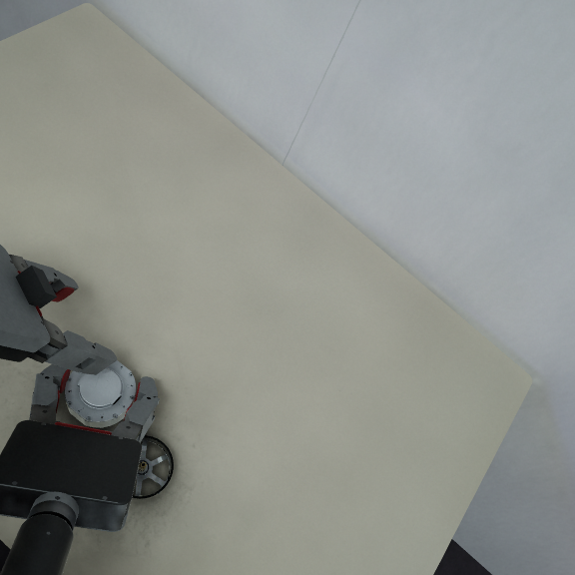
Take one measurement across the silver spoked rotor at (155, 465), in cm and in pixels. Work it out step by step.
Actual size ≈ 7.8 cm
Edges: (150, 498), (160, 440)
Size in pixels = √((160 - 150)² + (498 - 440)²) = 59 px
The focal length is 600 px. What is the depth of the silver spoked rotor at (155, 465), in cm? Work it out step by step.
Depth = focal length · actual size / size in pixels = 600 · 7.8 / 59 = 79.3 cm
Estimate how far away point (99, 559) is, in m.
0.78
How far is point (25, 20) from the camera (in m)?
1.43
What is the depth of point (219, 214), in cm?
108.6
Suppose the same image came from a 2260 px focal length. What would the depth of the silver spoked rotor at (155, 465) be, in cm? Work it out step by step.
Depth = focal length · actual size / size in pixels = 2260 · 7.8 / 59 = 298.8 cm
